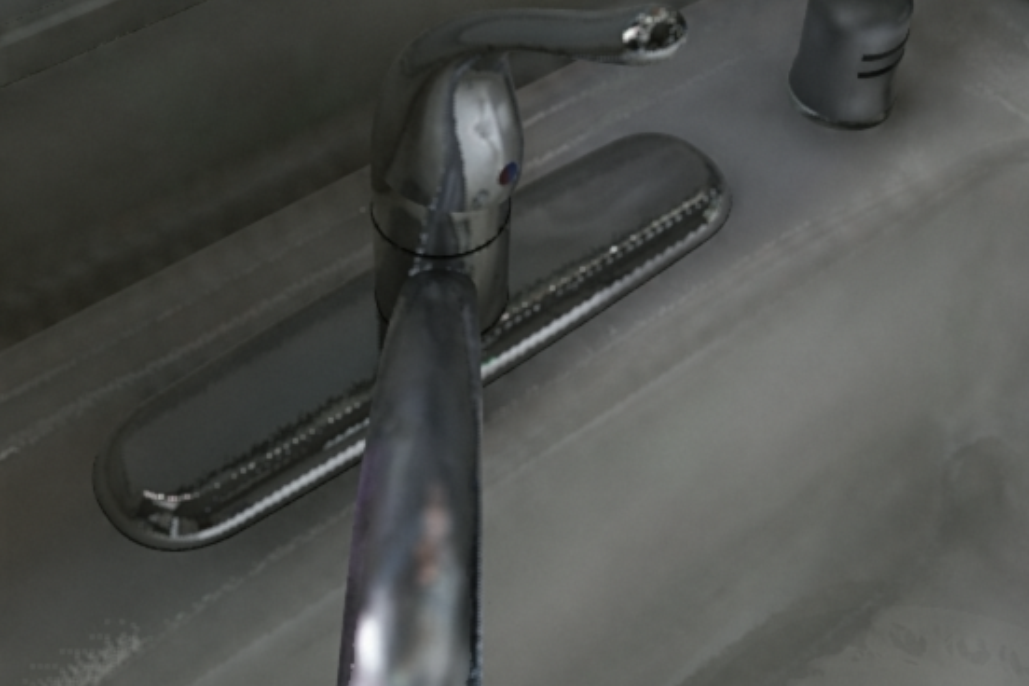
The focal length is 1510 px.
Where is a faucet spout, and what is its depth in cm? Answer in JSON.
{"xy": [435, 586], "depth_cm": 30.1}
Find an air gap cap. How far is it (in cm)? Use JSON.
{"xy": [854, 6], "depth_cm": 58.2}
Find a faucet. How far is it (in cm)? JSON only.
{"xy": [233, 466], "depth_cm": 47.2}
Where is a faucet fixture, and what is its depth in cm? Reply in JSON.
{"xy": [455, 131], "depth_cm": 43.5}
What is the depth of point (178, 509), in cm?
46.3
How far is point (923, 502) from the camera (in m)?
0.711
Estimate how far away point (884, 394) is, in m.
0.665
